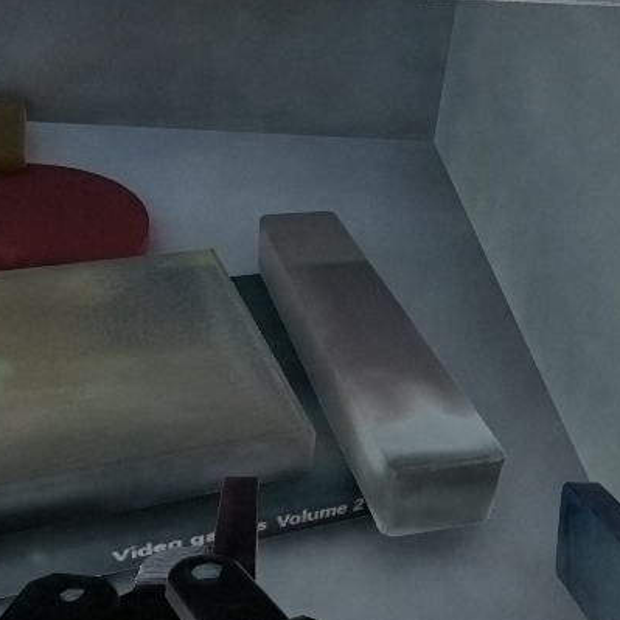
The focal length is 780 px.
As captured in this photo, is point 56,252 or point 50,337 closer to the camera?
point 50,337

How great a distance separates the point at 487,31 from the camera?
423 millimetres

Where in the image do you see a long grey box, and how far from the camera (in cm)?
(358, 344), 25.1 cm

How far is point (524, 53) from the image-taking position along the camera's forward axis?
0.359 m

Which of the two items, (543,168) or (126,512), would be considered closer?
(126,512)

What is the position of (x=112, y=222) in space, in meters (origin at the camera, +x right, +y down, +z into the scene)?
(-0.097, -0.043, 0.380)

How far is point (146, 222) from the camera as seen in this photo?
1.256 ft

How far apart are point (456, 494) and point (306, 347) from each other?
0.270ft

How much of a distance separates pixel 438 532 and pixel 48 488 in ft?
0.384

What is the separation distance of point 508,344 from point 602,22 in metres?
0.127

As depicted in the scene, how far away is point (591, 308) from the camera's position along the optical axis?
271mm

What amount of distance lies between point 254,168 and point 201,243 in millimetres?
106

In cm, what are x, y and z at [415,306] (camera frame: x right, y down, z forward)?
(4.7, -0.1, 35.3)

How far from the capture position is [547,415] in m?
0.292

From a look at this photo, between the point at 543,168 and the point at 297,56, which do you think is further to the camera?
the point at 297,56

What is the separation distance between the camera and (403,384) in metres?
0.234

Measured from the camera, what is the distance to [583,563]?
0.489 ft

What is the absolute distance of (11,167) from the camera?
42.2cm
